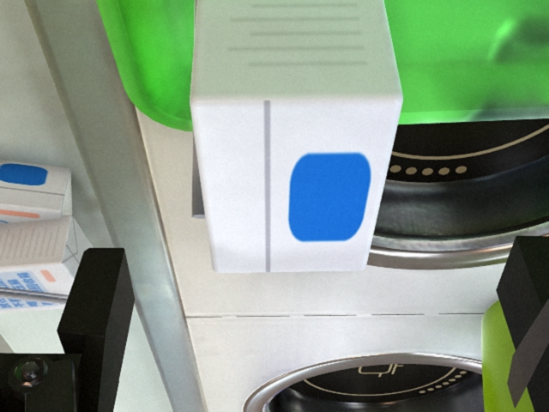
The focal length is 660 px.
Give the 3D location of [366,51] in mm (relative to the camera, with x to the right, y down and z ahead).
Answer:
(18, -30, 129)

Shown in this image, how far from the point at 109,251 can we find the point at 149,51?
0.126 m

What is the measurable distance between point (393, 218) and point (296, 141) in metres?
0.242

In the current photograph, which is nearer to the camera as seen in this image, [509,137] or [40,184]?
[509,137]

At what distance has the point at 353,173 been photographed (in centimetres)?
13.8

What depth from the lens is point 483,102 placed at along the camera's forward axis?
0.808 feet

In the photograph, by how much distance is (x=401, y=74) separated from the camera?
0.246 m

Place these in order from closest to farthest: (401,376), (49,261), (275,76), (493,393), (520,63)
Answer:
(275,76), (520,63), (493,393), (49,261), (401,376)

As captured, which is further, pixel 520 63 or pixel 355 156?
pixel 520 63

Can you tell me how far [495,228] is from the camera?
1.168 ft

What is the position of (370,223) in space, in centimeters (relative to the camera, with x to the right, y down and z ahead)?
(2.2, 0.4, 15.3)

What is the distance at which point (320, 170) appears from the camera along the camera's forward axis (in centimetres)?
13.7

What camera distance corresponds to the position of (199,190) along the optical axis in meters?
0.162

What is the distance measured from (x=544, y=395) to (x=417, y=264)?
0.262m

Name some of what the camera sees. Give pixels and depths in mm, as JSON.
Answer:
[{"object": "milk carton", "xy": [323, 141], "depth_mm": 130}]

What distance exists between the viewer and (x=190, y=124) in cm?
25.1

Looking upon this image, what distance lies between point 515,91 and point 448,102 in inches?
0.99

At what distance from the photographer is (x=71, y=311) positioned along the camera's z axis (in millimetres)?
110
